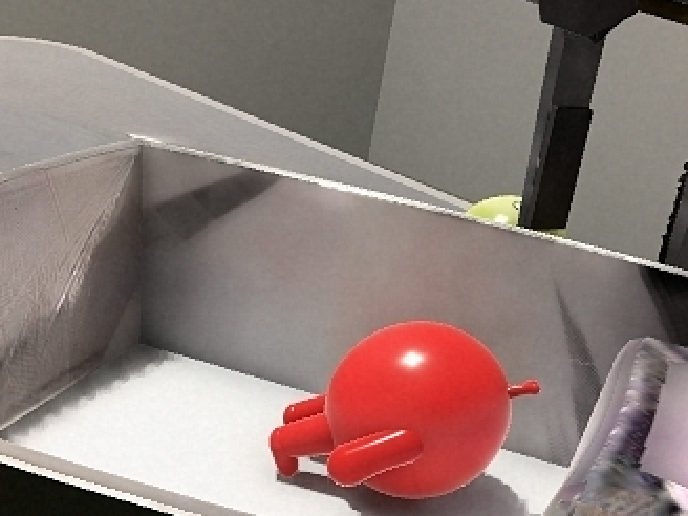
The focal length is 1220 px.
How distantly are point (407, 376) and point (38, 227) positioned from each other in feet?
0.379

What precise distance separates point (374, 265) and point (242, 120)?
0.404 metres

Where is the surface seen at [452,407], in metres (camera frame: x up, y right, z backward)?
(-0.039, 0.028, -0.317)

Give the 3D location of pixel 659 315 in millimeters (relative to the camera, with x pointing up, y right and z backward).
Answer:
(-17, 95, -360)

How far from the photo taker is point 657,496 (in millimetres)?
232

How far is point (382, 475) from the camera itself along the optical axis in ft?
1.063

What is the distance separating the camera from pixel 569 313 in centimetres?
36.9

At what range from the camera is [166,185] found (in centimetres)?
39.6

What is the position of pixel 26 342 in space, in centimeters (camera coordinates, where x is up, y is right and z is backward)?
(-2.4, -8.9, -35.4)

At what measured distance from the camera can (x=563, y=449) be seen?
375mm

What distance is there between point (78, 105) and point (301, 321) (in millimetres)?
381

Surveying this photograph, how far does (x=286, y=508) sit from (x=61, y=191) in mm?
114

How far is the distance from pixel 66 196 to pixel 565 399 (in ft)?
0.529

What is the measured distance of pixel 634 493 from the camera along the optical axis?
232 millimetres

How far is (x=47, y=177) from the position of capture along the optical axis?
357 mm

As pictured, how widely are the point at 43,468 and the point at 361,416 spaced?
0.133m

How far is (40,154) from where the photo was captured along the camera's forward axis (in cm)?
62.4

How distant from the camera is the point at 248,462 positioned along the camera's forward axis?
34.8 cm
